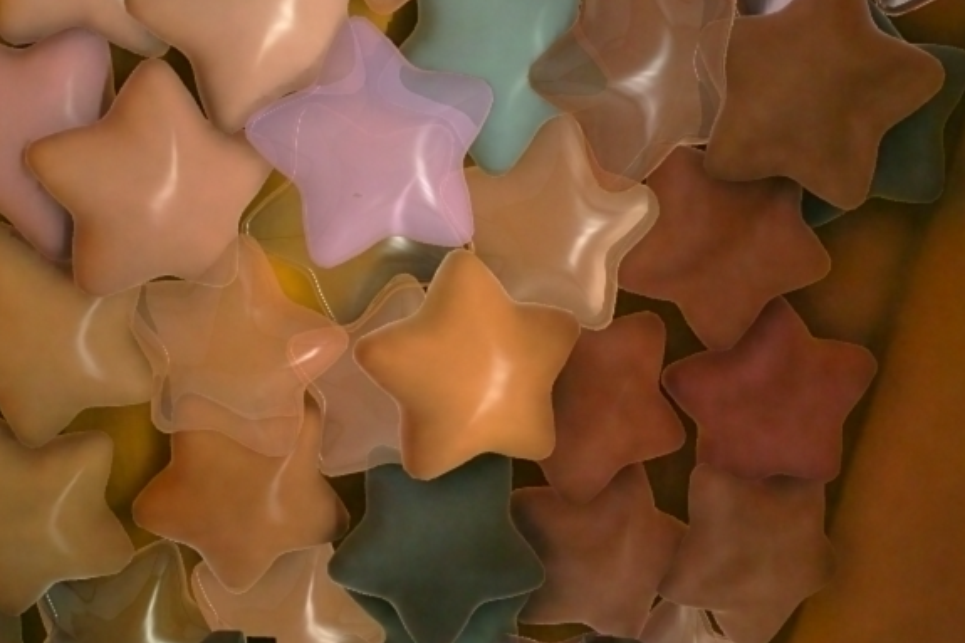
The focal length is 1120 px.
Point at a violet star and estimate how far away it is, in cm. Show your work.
Location: (390, 136)
Opposite edges: (305, 234), (462, 74)
Size in the image = √((462 - 305)² + (234 - 74)²) = 224 px
True size ≈ 1.9 cm
Depth = focal length · true size / size in the image = 1120 · 1.9 / 224 = 9.5 cm
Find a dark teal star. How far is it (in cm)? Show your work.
Location: (462, 544)
Opposite edges: (335, 582), (516, 528)
Size in the image = √((516 - 335)² + (582 - 528)²) = 189 px
True size ≈ 1.9 cm
Depth = focal length · true size / size in the image = 1120 · 1.9 / 189 = 11.3 cm
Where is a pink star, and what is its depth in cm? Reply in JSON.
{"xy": [52, 73], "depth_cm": 9.7}
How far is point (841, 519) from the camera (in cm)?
12.1
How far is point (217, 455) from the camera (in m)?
0.109
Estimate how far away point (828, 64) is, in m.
0.097
